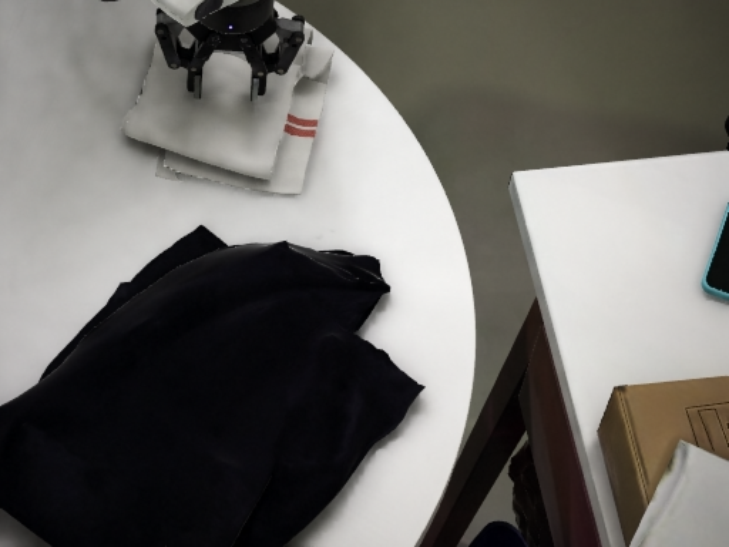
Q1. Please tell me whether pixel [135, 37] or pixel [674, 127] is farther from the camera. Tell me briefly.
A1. I think pixel [674, 127].

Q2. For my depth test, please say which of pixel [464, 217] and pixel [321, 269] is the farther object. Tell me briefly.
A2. Probably pixel [464, 217].

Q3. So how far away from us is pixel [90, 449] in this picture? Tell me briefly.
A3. About 5.7 feet.

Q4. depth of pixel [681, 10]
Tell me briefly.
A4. Around 10.3 feet.

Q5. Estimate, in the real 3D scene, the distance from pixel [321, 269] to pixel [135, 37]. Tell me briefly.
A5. About 1.1 feet apart.

